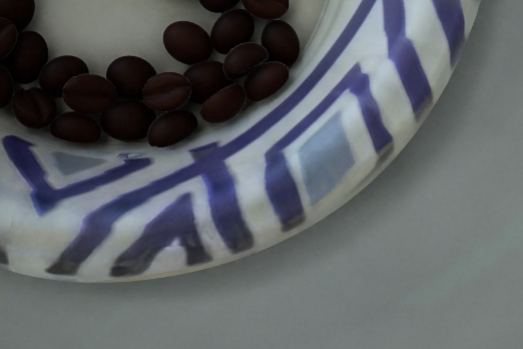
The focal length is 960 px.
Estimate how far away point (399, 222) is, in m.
0.22
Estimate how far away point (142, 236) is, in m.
0.17
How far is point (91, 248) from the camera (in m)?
0.17
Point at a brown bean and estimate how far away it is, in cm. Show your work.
Position in the image: (262, 81)
Opposite edges: (246, 94), (285, 65)
Size in the image = sqrt((285 - 246)^2 + (94 - 65)^2) = 49 px
Real size: about 1.1 cm
Distance from the camera = focal length * real size / size in the image = 960 * 1.1 / 49 = 21.6 cm
